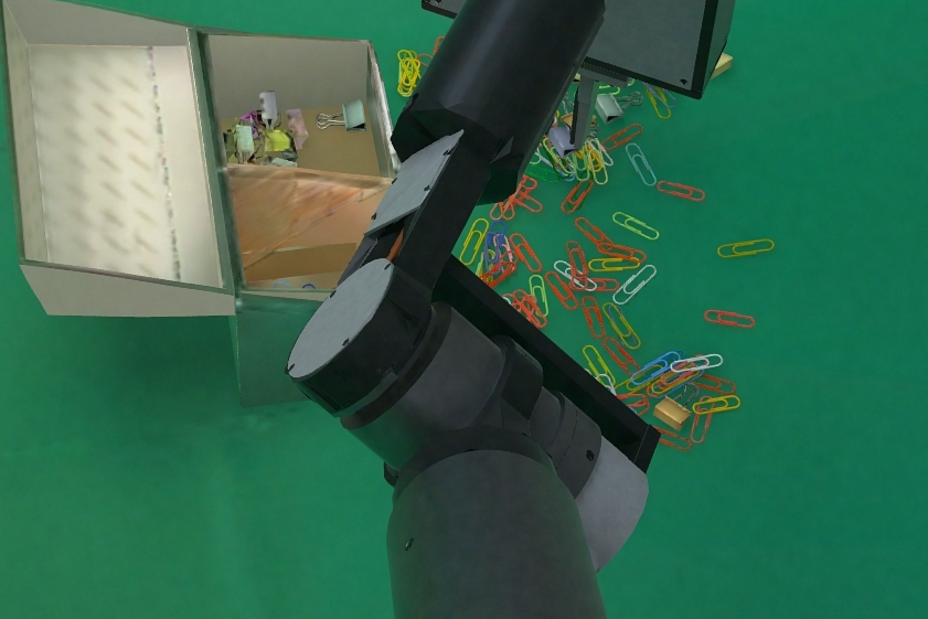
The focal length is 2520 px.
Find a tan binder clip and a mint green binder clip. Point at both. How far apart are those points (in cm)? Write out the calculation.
Tan binder clip: pixel (678, 419), depth ~ 132.9 cm
Mint green binder clip: pixel (354, 118), depth ~ 140.3 cm
Offset in the image plane ~ 23.6 cm
Depth offset = 140.3 - 132.9 = 7.4 cm
Straight-line distance = sqrt(offset in the image plane**2 + depth offset**2) = sqrt(23.6**2 + 7.4**2) = 24.7 cm
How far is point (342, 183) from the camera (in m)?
1.32
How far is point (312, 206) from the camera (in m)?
1.33
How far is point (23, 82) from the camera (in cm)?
130.6
